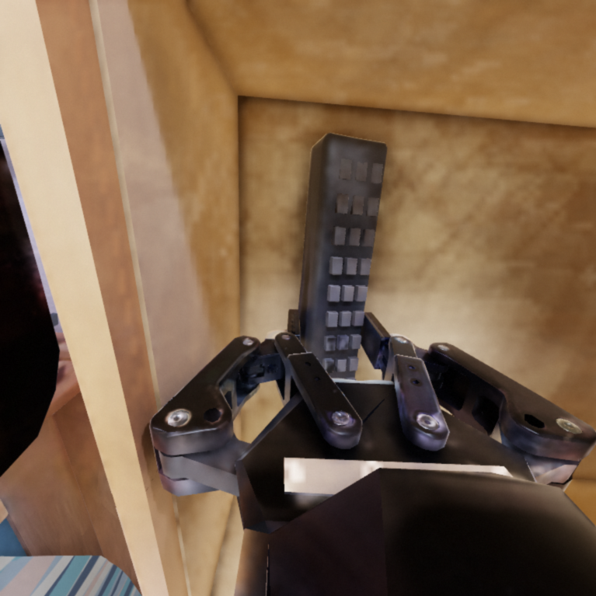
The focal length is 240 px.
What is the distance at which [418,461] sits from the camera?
6.5 cm

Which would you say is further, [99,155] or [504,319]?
[504,319]

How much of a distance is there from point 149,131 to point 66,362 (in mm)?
942

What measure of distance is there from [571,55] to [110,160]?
157 mm

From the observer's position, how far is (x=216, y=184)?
0.118 meters

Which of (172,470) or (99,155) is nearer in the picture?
(99,155)

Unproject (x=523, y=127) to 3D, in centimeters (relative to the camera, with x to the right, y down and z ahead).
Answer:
(13.8, -10.5, 14.8)

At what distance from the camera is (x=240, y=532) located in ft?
0.643

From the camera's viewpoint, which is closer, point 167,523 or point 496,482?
point 496,482

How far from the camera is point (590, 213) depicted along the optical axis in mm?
165

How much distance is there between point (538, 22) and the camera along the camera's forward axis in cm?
7.5

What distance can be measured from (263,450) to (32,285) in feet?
0.539

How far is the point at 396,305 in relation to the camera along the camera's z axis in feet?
0.621

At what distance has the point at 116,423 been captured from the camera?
67 millimetres

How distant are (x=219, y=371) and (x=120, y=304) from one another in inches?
1.77

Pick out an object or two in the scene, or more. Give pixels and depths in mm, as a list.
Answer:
- black bar (331, 187): 127 mm

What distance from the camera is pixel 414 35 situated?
8.5 cm

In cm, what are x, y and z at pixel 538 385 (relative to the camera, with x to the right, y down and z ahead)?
(21.5, 7.8, 21.5)
